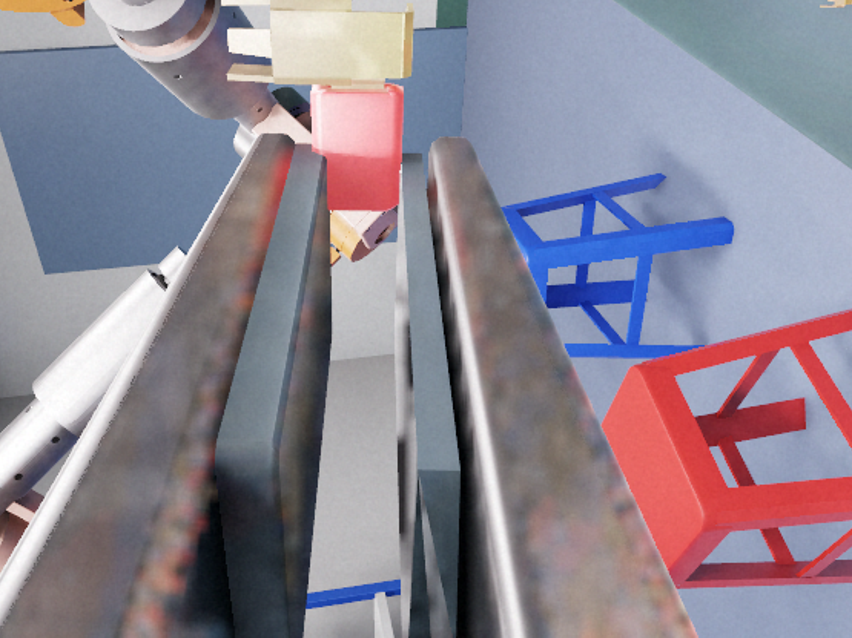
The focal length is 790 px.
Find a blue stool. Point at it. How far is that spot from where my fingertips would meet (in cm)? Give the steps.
Where the fingertips would meet: at (362, 245), depth ≈ 7.9 cm
Blue stool: at (573, 253), depth ≈ 169.6 cm
Ahead = object depth - fingertip depth = 169.6 - 7.9 = 161.7 cm
Right of the fingertips ≈ 41.2 cm
Down from the fingertips ≈ -10.8 cm
Distance = sqrt(ahead^2 + right^2 + down^2) = sqrt(161.7^2 + 41.2^2 + (-10.8)^2) = 167.2 cm
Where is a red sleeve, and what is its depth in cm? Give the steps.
Pixel: (359, 180)
Edge pixels: (356, 88), (356, 211)
Size in the image = 211 - 88 = 123 px
Real size ≈ 1.1 cm
Distance = focal length * real size / size in the image = 790 * 1.1 / 123 = 7.1 cm
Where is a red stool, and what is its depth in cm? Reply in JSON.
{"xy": [679, 462], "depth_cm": 112.6}
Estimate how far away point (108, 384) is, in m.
0.531
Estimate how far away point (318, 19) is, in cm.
6.3
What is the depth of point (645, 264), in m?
1.726
